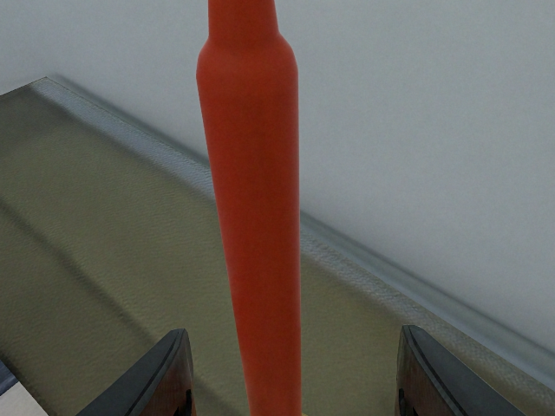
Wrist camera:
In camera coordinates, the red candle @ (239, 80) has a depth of 49 mm.
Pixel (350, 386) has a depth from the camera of 234 mm.
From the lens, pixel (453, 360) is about 82 mm away.
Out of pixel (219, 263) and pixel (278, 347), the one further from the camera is pixel (219, 263).
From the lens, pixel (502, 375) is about 235 mm away.
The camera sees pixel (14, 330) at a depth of 264 mm.
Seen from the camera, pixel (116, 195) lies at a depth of 344 mm.
